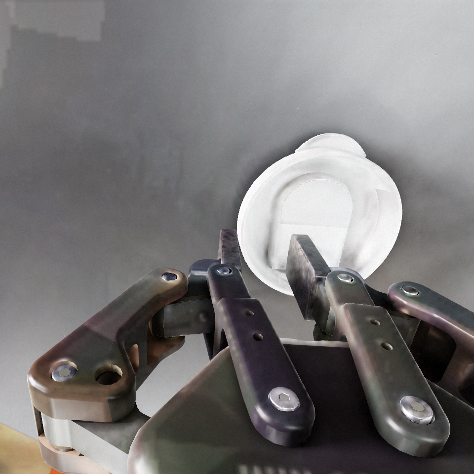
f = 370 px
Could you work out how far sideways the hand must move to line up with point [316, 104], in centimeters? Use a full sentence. Compared with the fingertips, point [316, 104] sits off to the side by 3.2 centimeters right.
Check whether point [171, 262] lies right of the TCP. nope
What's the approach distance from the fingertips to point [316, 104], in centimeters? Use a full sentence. Along where the gripper points, the separation between its tips and point [316, 104] is 5.4 centimeters.
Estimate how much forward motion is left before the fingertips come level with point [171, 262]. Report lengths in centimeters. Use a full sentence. In the pointing direction, the distance still to close between the jaws and point [171, 262] is 5.3 centimeters.
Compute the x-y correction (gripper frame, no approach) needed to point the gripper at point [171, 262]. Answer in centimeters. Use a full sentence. To line the gripper up with point [171, 262] in its own frame, it should move 4.6 centimeters left and 3.6 centimeters down.
